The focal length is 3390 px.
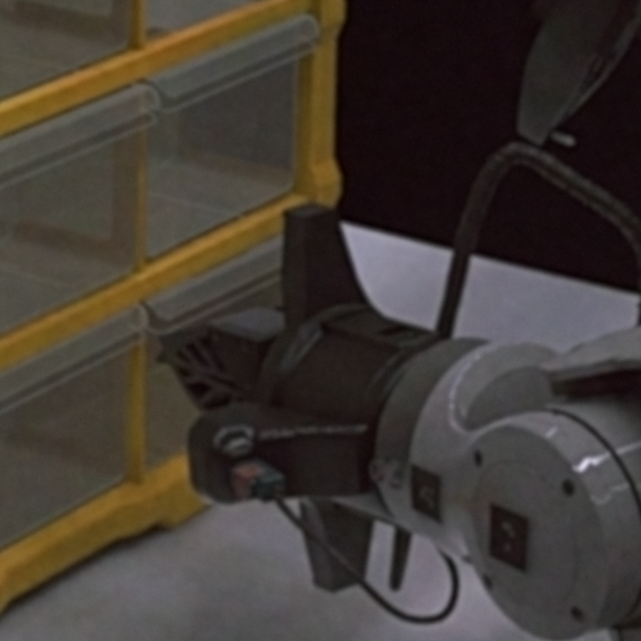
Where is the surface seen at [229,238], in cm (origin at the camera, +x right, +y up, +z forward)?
(-3.9, 3.5, 143.5)

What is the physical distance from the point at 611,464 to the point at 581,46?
13.93 inches

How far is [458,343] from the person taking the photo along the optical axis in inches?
47.50

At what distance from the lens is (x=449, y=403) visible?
1.172 meters

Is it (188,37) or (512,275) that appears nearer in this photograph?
(188,37)

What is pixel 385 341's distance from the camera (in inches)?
48.25

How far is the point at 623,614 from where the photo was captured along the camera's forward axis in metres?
1.118

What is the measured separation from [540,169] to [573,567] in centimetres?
20.5

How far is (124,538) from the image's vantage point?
1.431 meters

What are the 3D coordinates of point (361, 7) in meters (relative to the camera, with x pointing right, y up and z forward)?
(0.040, 0.304, 3.290)

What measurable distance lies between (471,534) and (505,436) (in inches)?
1.72

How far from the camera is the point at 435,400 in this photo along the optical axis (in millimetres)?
1178

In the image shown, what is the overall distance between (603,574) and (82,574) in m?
0.353

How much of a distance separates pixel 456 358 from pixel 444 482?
5.3cm

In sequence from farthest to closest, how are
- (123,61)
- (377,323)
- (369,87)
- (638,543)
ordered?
(369,87)
(123,61)
(377,323)
(638,543)

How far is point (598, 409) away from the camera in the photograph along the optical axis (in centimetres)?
112.5

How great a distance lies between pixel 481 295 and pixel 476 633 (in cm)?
37.5

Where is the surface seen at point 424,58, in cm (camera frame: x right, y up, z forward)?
(10.0, 25.2, 326.6)

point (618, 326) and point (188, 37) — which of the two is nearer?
point (188, 37)

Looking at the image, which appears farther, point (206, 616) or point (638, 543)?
point (206, 616)

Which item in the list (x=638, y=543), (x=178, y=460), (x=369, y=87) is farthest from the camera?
(x=369, y=87)

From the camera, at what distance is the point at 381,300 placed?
1.695 m

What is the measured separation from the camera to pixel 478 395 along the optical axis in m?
1.179
